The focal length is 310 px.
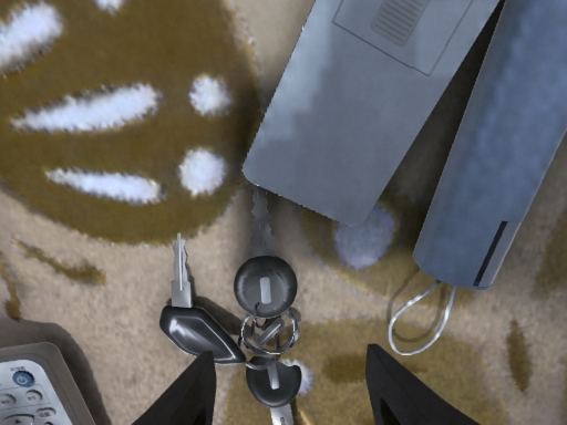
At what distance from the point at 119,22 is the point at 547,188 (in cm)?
17.7

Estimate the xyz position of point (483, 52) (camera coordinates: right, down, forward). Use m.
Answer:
(0.075, -0.060, 0.118)

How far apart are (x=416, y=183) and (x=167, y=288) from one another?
0.397ft

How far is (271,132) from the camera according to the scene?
0.104 meters

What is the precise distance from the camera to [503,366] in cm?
15.5

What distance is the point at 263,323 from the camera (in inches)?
6.07

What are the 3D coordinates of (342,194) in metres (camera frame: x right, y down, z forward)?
(0.021, -0.006, 0.112)

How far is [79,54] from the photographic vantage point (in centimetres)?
11.2

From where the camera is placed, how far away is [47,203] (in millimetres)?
130

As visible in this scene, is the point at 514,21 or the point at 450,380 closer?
the point at 514,21

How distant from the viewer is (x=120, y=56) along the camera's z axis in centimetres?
11.3

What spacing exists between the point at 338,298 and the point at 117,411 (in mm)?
130

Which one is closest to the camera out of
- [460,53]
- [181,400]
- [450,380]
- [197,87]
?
[181,400]

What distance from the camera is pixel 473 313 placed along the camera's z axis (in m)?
0.149

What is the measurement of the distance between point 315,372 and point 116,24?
176mm

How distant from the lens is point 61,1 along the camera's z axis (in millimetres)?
107

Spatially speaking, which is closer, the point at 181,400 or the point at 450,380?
the point at 181,400
